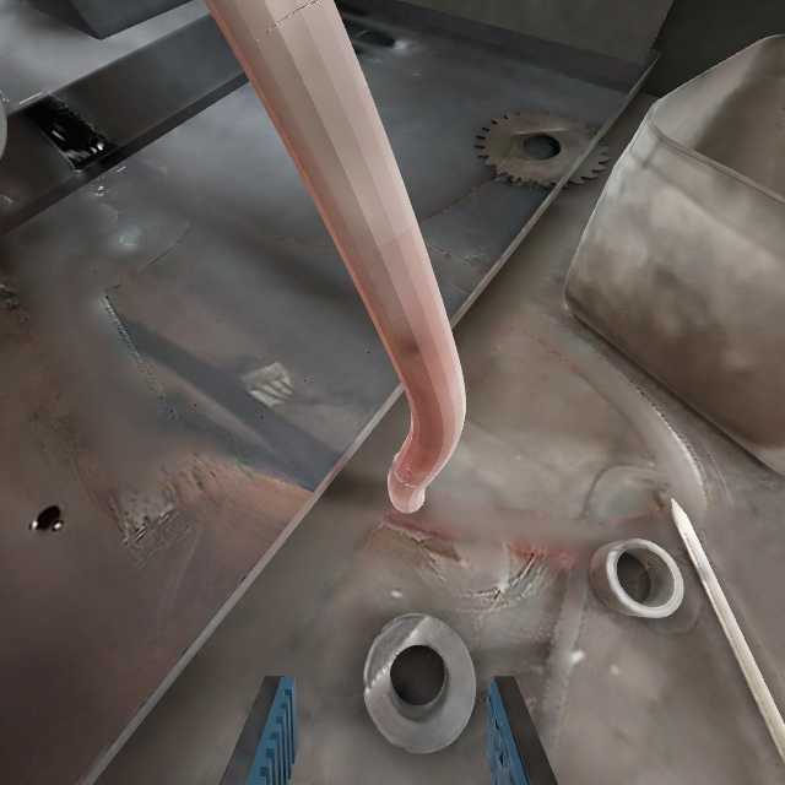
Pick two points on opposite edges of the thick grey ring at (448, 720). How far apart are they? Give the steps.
True span ≈ 4.3 cm
Edges: (363, 683), (475, 683)
Apparent span = 475 - 363 = 112 px
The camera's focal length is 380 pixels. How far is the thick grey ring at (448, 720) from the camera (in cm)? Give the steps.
Distance from the camera = focal length * true span / apparent span = 380 * 4.3 / 112 = 14.6 cm
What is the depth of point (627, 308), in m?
0.198
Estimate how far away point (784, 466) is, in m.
0.181
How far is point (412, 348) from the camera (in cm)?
8.7
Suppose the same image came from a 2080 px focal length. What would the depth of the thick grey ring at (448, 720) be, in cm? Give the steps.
Distance from the camera = focal length * true span / apparent span = 2080 * 4.3 / 112 = 79.9 cm
